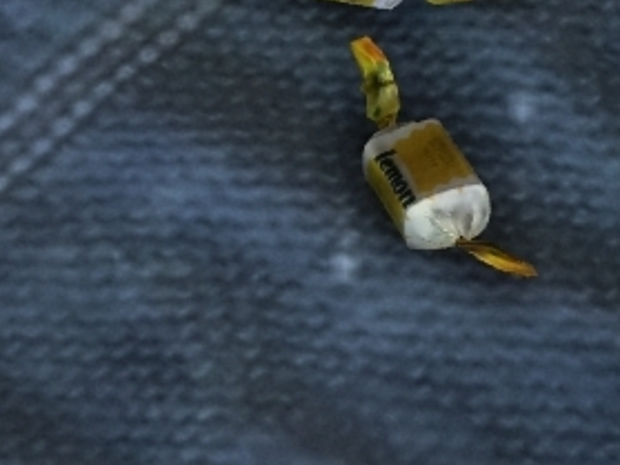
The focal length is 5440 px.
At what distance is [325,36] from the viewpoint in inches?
37.94

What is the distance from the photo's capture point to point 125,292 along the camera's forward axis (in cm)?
92.4

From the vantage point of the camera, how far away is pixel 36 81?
955mm

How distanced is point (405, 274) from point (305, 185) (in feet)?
0.083

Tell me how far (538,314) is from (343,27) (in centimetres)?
7.3

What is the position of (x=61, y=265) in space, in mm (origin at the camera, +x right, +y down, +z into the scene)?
(-42, 6, 927)

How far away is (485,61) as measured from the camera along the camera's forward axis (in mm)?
959

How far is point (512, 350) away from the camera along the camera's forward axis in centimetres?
91.9

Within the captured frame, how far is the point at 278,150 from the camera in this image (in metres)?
0.943

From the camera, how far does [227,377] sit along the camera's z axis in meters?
0.910

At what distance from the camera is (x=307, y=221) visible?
0.933 metres

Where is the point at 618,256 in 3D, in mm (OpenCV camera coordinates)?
(53, 4, 933)

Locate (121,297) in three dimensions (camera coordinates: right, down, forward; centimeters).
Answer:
(-3.2, 1.1, 92.3)

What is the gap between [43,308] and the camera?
3.022ft
